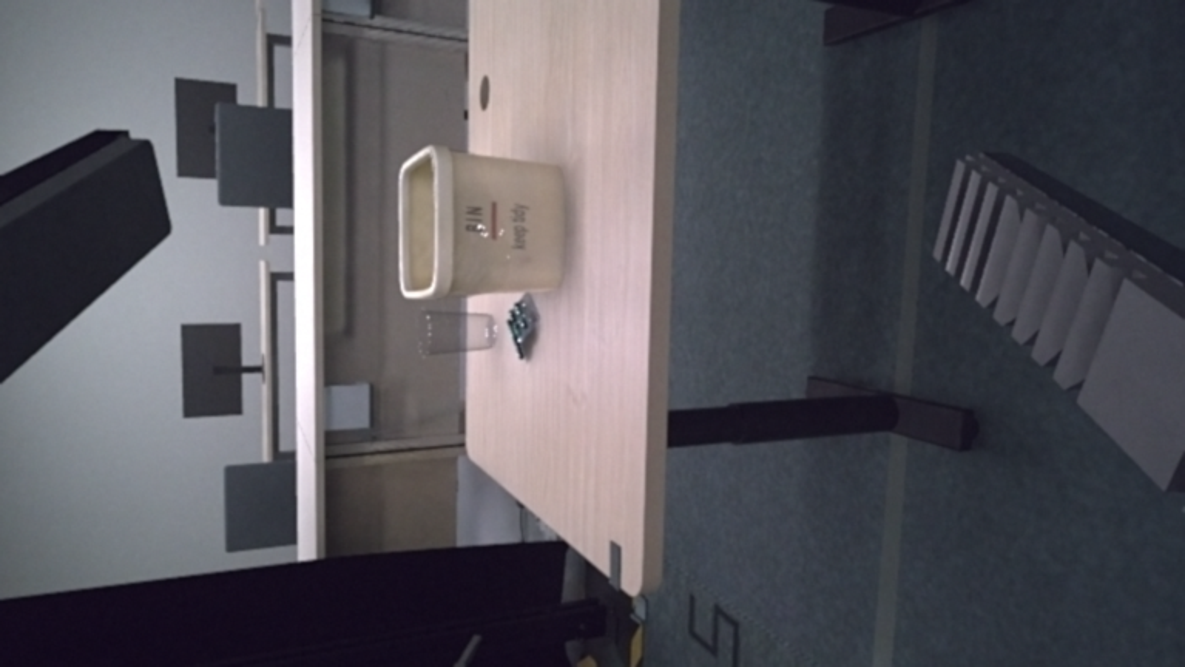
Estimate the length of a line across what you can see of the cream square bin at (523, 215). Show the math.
Physical span ≈ 14.6 cm
Edges: (499, 293), (512, 159)
Span in pixels = √((512 - 499)² + (293 - 159)²) = 135 px
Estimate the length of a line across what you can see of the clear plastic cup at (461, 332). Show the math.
Physical span ≈ 11.3 cm
Edges: (418, 332), (496, 332)
Span in pixels = 496 - 418 = 78 px
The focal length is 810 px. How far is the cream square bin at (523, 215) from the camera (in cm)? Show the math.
Distance from the camera = focal length × physical span / span in pixels = 810 × 14.6 / 135 = 87.6 cm
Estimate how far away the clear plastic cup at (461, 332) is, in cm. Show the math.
Distance from the camera = focal length × physical span / span in pixels = 810 × 11.3 / 78 = 117.3 cm
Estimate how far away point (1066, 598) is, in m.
1.03
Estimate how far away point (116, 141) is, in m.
0.09
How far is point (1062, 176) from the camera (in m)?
1.02
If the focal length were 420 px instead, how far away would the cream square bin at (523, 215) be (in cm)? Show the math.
Distance from the camera = focal length × physical span / span in pixels = 420 × 14.6 / 135 = 45.4 cm
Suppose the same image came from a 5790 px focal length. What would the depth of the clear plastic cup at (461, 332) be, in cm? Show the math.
Distance from the camera = focal length × physical span / span in pixels = 5790 × 11.3 / 78 = 838.8 cm
